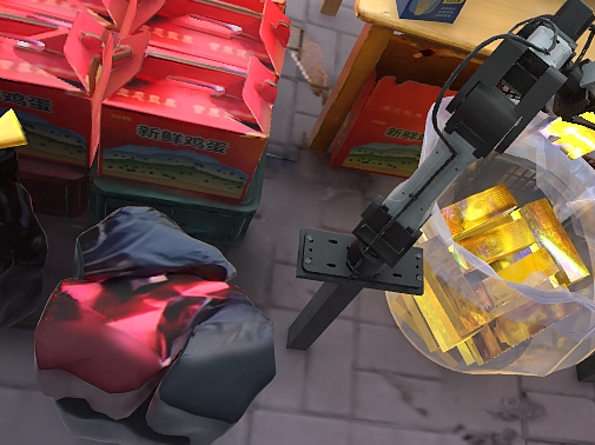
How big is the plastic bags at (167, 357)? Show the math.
True span ≈ 30.4 cm
Edge pixels: (57, 285), (246, 409)
Span in the image = sqrt((246 - 57)^2 + (409 - 285)^2) = 226 px
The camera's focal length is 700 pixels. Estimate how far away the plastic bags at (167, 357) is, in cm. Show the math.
Depth = focal length * true span / span in the image = 700 * 30.4 / 226 = 94.2 cm
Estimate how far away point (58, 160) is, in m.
1.29
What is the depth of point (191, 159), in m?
1.26
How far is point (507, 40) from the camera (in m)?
0.85
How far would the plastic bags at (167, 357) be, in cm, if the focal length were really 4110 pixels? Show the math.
Depth = focal length * true span / span in the image = 4110 * 30.4 / 226 = 552.8 cm
